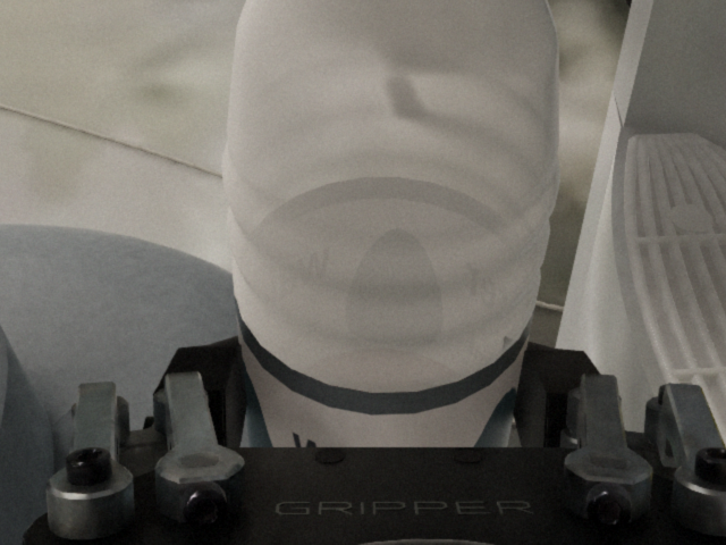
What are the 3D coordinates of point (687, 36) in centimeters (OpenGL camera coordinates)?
(11.0, 8.0, -32.3)

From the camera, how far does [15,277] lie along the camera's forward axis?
517 mm

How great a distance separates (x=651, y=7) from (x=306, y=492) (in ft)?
0.806

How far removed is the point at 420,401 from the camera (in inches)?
7.02

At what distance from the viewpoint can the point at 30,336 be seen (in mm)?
483

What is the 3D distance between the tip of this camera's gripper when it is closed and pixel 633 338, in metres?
0.084

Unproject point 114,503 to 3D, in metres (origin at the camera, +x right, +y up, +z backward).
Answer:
(-0.029, -0.027, -0.114)

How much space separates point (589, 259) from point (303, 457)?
282mm

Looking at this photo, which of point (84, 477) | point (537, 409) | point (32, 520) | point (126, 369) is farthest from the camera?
point (126, 369)

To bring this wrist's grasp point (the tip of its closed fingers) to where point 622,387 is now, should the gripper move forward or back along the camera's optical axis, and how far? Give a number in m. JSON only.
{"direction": "forward", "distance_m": 0.051}

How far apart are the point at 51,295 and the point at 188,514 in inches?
16.50

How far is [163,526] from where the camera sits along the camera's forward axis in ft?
0.389

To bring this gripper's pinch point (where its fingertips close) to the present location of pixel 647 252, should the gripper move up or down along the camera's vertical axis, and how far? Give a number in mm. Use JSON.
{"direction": "up", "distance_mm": 23}

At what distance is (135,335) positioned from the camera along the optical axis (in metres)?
0.488

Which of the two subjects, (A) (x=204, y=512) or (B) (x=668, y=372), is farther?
(B) (x=668, y=372)

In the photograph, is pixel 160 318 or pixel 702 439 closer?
pixel 702 439

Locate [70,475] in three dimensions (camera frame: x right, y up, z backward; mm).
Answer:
(-35, -24, -115)

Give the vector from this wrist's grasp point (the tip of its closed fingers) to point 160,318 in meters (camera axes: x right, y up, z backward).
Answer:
(-0.108, -0.007, -0.264)

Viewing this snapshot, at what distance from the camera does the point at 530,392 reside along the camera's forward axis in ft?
0.622

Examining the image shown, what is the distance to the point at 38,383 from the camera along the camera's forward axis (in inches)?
17.87

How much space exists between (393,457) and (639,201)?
206mm

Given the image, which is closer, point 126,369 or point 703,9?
point 703,9

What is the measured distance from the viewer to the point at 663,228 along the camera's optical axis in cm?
30.8

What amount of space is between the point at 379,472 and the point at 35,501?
0.292 metres

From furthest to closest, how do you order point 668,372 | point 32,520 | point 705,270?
1. point 32,520
2. point 705,270
3. point 668,372

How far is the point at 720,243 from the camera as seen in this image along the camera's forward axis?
302 mm
